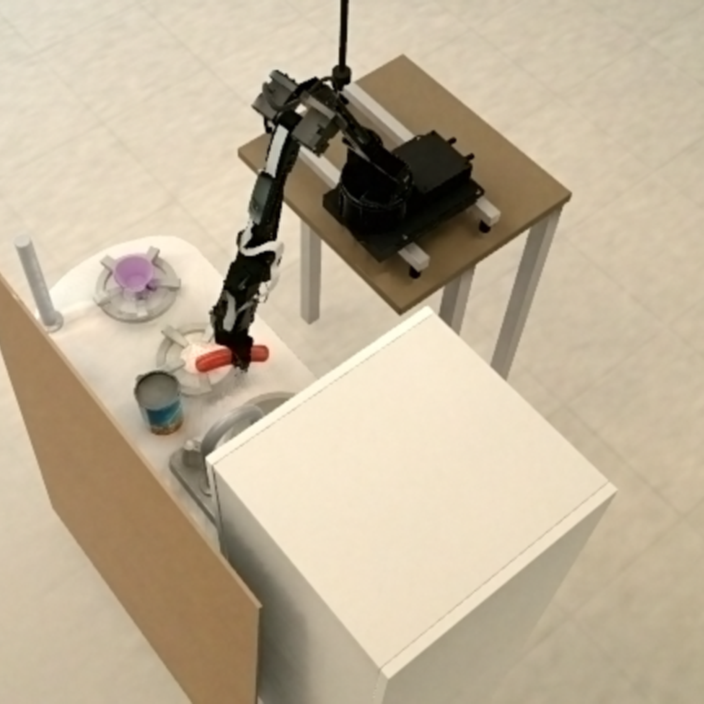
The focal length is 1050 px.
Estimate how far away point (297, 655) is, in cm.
127.7
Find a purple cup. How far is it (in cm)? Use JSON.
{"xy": [131, 279], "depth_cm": 165.1}
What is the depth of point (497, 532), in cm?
104.1
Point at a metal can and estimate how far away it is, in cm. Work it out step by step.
Position in the image: (167, 393)
Edge pixels: (154, 370), (163, 434)
Span in the image = sqrt((163 - 154)**2 + (434 - 370)**2) = 65 px
True span ~ 9.6 cm
Distance = focal length * true span / span in the image = 1050 * 9.6 / 65 = 155.1 cm
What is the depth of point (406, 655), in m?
0.98
